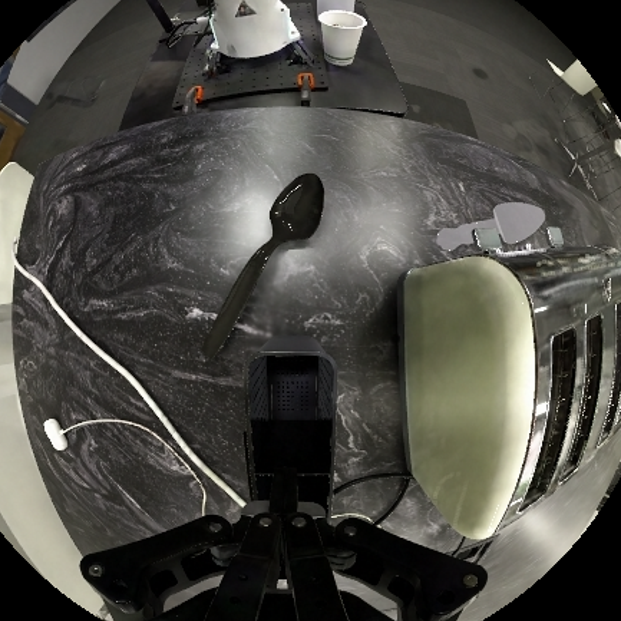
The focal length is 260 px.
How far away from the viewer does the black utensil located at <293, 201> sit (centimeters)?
25.7 cm
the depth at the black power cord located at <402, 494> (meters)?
0.268 m
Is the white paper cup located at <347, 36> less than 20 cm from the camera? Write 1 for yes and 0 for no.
0
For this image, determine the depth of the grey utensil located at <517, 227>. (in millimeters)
273 mm
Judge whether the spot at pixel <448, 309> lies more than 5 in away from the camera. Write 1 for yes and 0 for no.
1
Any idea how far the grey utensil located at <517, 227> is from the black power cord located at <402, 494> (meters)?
0.398 m
